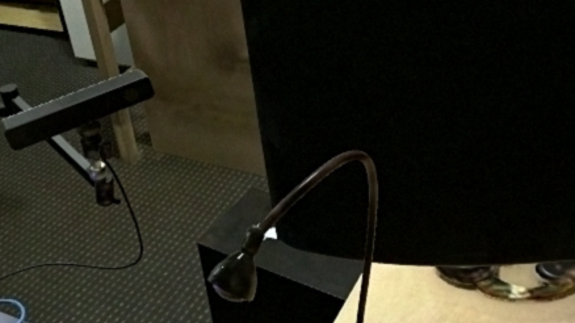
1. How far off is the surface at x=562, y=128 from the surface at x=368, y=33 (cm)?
21.3 cm
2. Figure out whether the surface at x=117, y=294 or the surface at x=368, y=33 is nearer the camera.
The surface at x=368, y=33
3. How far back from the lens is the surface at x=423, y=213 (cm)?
79.4 cm
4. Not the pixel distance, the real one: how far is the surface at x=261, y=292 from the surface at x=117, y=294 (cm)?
72.0 cm
